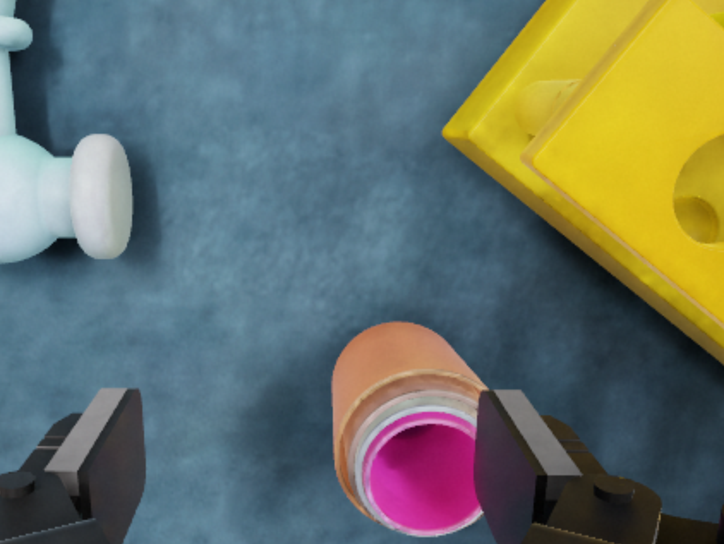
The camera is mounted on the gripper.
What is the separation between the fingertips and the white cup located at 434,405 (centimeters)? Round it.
5 centimeters.
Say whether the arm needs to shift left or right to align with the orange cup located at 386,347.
Right.
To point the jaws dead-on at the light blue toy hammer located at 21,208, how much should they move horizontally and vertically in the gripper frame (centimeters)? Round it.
8 centimeters left, then 3 centimeters up.
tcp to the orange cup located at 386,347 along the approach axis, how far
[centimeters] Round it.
7 centimeters.
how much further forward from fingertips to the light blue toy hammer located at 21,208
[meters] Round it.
0.07 meters.
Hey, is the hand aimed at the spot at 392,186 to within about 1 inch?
Nope.
